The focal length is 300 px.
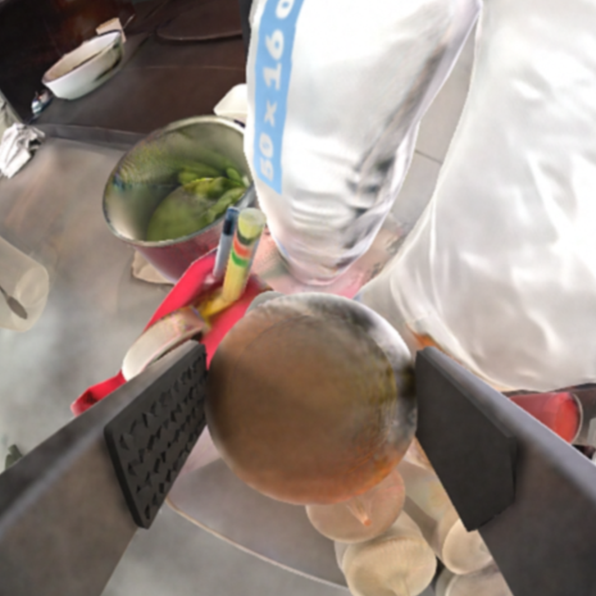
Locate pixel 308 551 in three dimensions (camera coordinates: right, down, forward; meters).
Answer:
(0.005, 0.177, 0.161)

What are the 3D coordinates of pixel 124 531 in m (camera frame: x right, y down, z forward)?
(-0.032, 0.042, 0.037)

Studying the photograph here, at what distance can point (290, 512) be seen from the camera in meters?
0.21

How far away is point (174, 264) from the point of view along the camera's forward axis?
257mm

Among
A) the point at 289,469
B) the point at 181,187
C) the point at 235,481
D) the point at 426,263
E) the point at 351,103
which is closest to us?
the point at 289,469

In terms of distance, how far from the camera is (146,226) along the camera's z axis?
31.7cm

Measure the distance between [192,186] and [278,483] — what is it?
34.3 centimetres

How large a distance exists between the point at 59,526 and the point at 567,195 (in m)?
0.16

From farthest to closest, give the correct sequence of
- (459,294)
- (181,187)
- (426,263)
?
1. (181,187)
2. (426,263)
3. (459,294)

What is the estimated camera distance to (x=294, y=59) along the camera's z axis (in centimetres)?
9.9

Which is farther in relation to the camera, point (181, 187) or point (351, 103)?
point (181, 187)

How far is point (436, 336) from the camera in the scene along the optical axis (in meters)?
0.18

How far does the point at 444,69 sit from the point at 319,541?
305 millimetres

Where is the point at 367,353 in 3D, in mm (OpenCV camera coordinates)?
(20, 16, 84)

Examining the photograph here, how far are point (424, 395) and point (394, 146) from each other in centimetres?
11.5

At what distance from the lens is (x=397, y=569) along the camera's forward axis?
101mm

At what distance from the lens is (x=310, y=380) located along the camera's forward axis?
82 millimetres

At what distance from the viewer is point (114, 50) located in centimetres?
37.6

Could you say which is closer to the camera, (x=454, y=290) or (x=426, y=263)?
(x=454, y=290)

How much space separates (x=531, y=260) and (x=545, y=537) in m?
0.11

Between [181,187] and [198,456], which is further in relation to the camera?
[181,187]

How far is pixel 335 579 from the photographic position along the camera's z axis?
13.5 cm

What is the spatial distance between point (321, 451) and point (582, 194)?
128 mm
